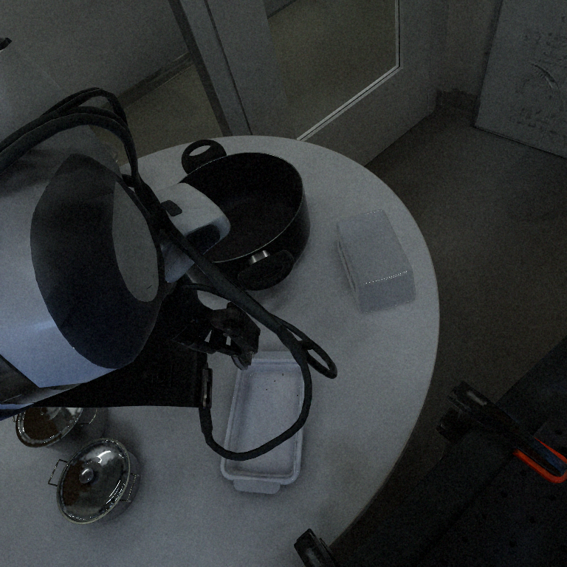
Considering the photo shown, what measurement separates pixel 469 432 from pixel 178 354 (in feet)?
0.959

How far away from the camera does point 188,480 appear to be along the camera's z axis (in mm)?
530

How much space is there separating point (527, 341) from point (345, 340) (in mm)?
925

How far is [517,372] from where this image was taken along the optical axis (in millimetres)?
1205

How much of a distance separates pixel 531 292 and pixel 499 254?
177mm

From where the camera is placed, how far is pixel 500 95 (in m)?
1.678

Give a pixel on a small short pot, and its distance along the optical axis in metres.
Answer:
(117, 507), 0.510 metres

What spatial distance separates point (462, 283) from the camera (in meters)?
1.413

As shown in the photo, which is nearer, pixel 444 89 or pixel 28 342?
pixel 28 342

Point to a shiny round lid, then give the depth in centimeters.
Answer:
(90, 491), 50.5 centimeters

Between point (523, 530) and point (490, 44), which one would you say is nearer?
point (523, 530)

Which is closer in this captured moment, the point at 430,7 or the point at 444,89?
the point at 430,7

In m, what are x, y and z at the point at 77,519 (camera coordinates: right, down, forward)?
(-0.246, 0.283, 0.497)

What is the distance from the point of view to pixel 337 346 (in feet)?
1.939

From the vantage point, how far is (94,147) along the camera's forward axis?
0.235 metres

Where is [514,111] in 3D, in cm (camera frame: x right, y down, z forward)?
(93.1, -69.3, 167.4)

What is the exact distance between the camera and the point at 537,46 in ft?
4.853

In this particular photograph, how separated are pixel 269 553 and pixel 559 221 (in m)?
1.502

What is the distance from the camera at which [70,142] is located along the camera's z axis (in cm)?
21.2
